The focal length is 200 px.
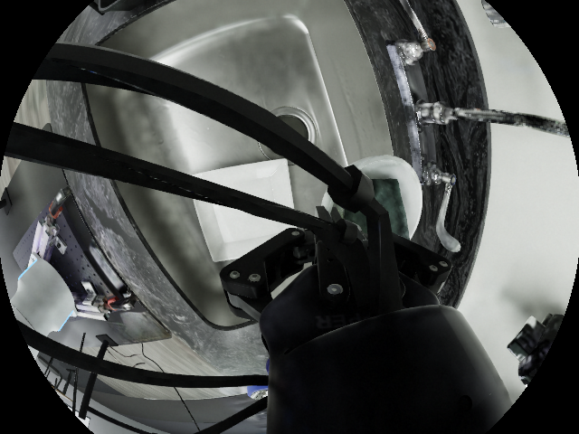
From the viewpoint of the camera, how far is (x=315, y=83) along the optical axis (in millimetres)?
330

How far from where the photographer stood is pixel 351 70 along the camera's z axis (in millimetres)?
255

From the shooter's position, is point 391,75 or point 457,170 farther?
point 457,170

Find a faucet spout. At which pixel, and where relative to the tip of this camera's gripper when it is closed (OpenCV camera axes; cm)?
(474, 116), offset (18.7, -11.8, -2.9)

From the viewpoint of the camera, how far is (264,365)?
15.65 inches

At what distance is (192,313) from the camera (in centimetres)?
29.1

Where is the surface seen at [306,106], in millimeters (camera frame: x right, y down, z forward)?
(32, -215, 349)

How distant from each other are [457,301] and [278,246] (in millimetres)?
504

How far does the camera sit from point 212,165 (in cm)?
35.3

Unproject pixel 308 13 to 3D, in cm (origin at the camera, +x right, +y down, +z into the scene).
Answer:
(3.6, -37.3, 23.1)

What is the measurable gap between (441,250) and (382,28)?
45.7 centimetres

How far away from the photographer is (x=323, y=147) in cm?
38.8

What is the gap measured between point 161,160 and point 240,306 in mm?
355

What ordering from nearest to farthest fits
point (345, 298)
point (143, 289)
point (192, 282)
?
point (345, 298), point (143, 289), point (192, 282)

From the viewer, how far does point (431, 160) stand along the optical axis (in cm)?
26.4

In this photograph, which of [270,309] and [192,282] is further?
[192,282]

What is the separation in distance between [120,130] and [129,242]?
21.2 cm

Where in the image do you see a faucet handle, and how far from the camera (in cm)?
(429, 46), 14.7 cm

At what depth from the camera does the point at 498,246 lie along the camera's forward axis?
8.54 inches
